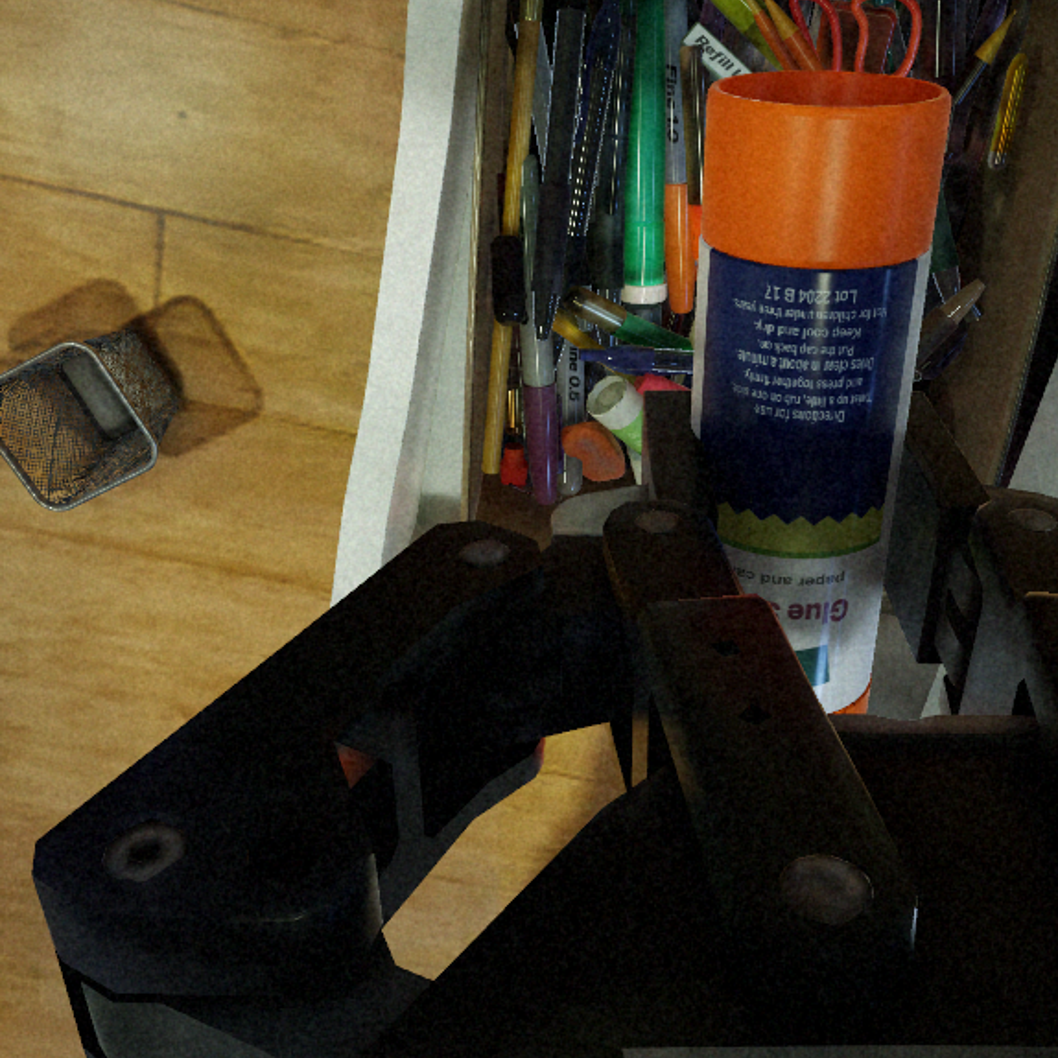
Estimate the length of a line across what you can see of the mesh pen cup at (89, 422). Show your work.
Real size ≈ 10.0 cm
Edges: (51, 346), (120, 484)
Apparent size = sqrt((120 - 51)^2 + (484 - 346)^2) = 154 px
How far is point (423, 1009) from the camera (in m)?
0.08
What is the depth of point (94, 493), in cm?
82.1
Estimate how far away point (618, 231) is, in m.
0.46
